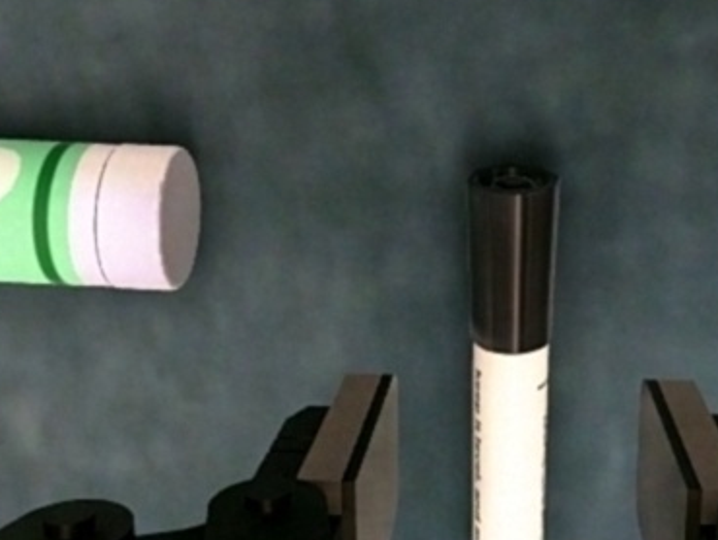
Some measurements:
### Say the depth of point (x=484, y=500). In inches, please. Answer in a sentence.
Seen from the camera, point (x=484, y=500) lies at a depth of 8.3 in.

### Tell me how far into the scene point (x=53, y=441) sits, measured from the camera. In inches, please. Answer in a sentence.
The distance from the camera to point (x=53, y=441) is 9.2 in.

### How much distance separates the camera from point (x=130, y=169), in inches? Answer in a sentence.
The z-distance from the camera to point (x=130, y=169) is 7.3 in.

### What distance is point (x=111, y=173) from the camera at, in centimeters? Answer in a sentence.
Looking through the camera, point (x=111, y=173) is about 18.6 cm away.

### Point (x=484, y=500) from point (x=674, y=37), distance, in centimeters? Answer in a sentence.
Measured point to point, point (x=484, y=500) and point (x=674, y=37) are 9.3 cm apart.

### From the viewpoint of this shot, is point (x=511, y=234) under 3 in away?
No.

